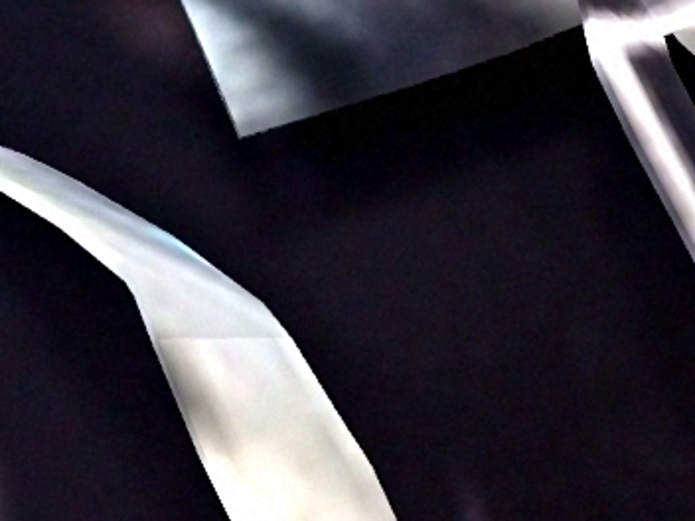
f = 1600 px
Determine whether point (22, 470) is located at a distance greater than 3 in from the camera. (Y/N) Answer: Y.
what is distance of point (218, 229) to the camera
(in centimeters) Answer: 14.2
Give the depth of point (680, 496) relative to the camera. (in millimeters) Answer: 146
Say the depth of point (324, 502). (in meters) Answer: 0.095
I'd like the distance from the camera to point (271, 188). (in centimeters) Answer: 14.4
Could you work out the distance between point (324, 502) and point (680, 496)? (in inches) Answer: 2.4
